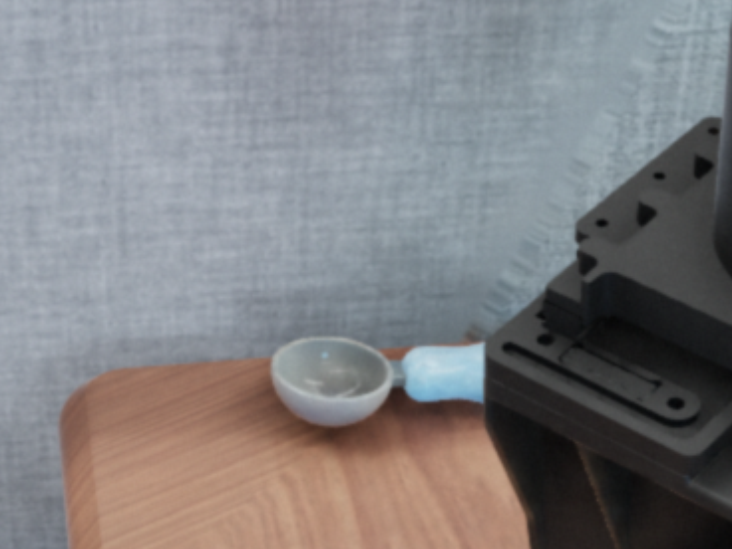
> Could you estimate how far the spot at pixel (717, 205) is from the camera, in centimetres? Leave out the unit.
44.2
> Distance of the scoop @ (327, 366) relative to the spot at pixel (617, 301), in centimetres? Leave out the unit.
27.7
> How much larger is the depth of the spot at pixel (217, 468) than that of the spot at pixel (617, 301), in centimetres? Leave out the unit.
23.9
> What's the z-distance of the scoop @ (327, 366) from the camera, in centimetres? Leave out the unit.
71.4
